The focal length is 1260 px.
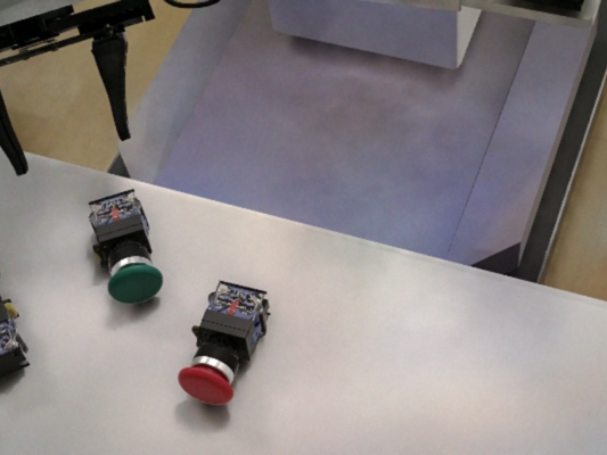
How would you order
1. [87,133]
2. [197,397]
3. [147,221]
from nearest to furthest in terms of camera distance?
[197,397] → [147,221] → [87,133]

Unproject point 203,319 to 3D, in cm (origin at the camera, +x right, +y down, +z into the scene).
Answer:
(-6.5, 6.0, 82.1)

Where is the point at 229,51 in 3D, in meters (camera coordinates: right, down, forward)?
(-0.100, -0.238, 1.703)

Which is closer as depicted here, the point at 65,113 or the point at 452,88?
the point at 452,88

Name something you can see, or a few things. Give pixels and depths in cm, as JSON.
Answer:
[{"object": "green button", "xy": [124, 209], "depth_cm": 87.8}]

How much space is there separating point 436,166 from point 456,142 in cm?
4.4

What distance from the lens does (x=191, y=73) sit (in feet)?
5.58

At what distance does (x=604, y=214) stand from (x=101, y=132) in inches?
29.28

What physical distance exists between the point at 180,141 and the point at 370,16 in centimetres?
29.1

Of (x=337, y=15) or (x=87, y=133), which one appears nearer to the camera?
(x=337, y=15)

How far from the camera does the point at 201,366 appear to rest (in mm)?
802

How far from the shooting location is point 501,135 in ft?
5.20

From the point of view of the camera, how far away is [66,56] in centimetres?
198.3

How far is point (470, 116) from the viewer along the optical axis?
1.60 meters

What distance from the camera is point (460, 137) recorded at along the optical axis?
1.58 m

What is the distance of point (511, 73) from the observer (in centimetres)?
163.3

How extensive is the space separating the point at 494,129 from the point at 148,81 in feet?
1.97

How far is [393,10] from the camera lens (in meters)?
1.56
